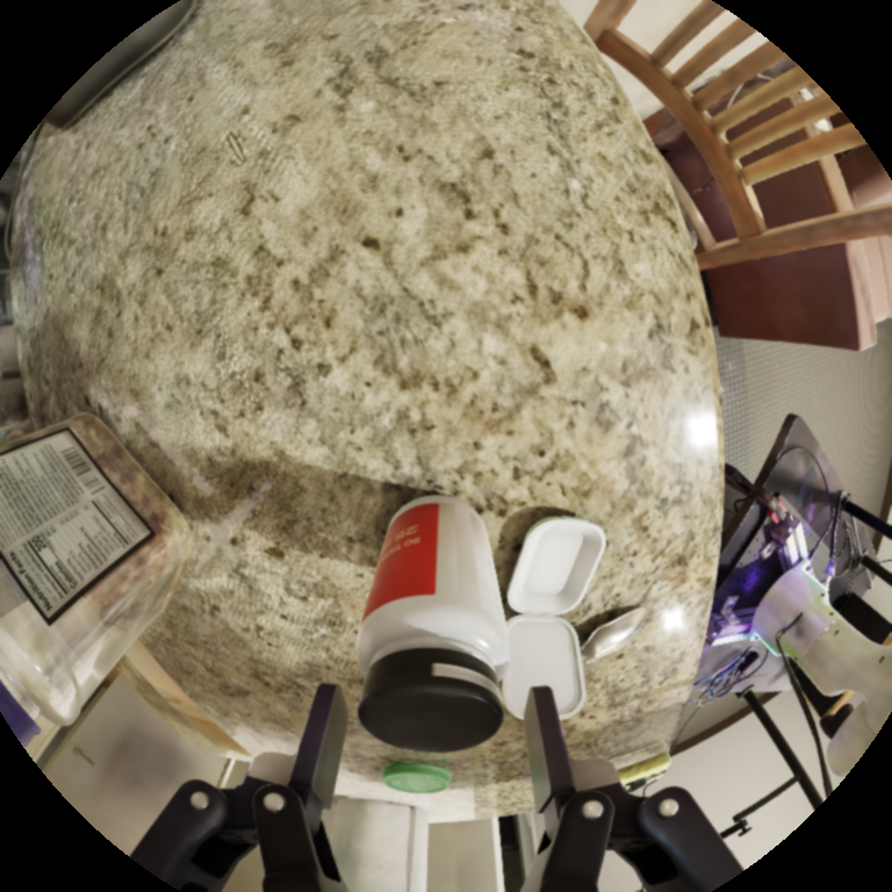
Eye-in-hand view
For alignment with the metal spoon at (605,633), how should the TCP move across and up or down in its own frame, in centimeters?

You'd move 10.2 cm to the right and 5.9 cm down.

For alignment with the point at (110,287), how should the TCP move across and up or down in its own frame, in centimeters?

The sideways and vertical offset from the gripper's axis to the point at (110,287) is 20.3 cm to the left and 16.1 cm up.

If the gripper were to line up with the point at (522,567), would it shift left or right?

Should be right.

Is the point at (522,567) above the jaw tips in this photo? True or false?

True.

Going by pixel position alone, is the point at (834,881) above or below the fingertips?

The point at (834,881) appears below the fingertips in the 2D image.

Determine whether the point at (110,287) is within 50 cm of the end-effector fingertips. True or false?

true

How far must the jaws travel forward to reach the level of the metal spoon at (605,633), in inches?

Estimated 3.0 in.

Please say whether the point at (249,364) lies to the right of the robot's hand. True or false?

false

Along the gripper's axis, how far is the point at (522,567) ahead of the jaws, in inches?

3.0 in ahead.

